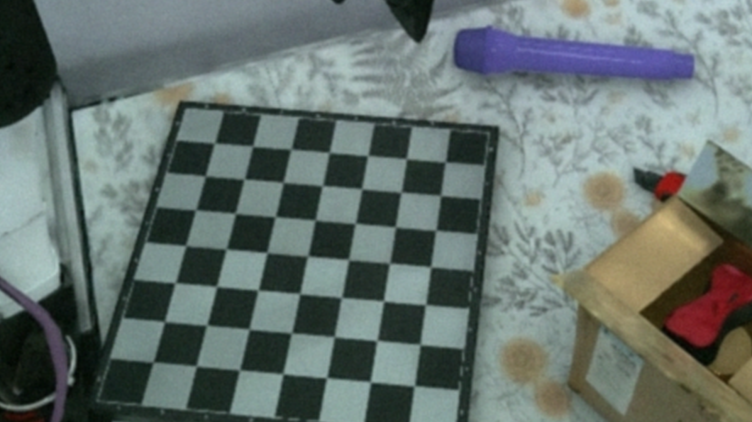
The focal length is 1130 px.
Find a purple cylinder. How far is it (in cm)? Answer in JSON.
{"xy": [525, 53], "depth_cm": 109.7}
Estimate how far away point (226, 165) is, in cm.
104.0
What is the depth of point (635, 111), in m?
1.104
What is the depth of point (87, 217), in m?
1.031
